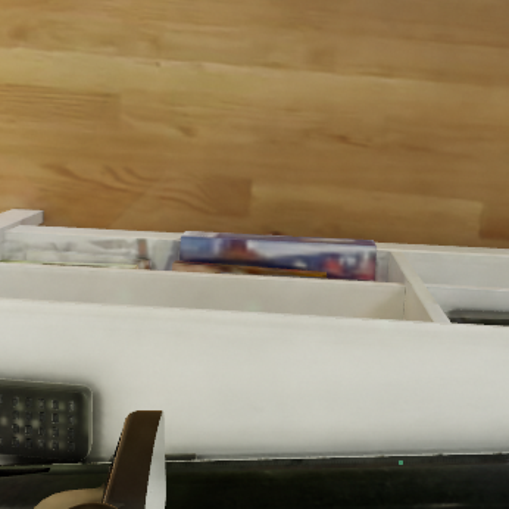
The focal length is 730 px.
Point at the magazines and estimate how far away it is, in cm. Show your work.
Position in the image: (103, 258)
Endpoints: (26, 253), (151, 264)
Span in pixels = √((151 - 26)² + (264 - 253)²) = 125 px
Actual span ≈ 17.5 cm
Depth = focal length · actual span / span in pixels = 730 · 17.5 / 125 = 102.2 cm
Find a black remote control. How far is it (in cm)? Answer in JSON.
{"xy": [9, 418], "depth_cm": 54.1}
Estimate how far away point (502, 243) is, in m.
1.131
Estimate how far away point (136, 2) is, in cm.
111.1
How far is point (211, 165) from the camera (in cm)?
114.7
